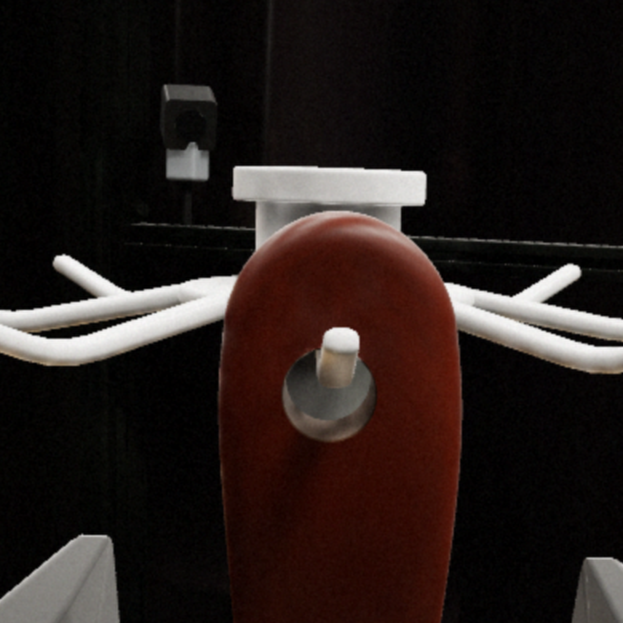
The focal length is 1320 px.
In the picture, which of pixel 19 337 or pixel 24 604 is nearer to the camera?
pixel 24 604

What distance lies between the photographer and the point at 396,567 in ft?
0.434

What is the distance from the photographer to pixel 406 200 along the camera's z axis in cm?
16.7

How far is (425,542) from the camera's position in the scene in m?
0.132

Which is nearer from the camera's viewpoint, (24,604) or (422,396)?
(24,604)

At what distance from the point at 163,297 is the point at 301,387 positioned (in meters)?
0.022

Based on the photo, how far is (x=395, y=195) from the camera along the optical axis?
0.543 ft

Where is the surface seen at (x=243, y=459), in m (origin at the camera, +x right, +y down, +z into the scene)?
(-0.007, 0.015, 0.131)

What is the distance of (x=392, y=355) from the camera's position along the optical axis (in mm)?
130

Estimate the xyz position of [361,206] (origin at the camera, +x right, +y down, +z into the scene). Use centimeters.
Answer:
(0.6, -1.3, 16.7)

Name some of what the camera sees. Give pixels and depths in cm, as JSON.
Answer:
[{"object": "white hook stand", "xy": [186, 312], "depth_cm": 15.7}]

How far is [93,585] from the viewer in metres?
0.106

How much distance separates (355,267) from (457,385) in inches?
0.62

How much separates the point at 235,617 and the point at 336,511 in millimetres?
16

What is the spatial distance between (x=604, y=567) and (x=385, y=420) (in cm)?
2.9

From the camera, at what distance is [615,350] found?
0.145 metres

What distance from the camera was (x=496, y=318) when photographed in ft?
0.514
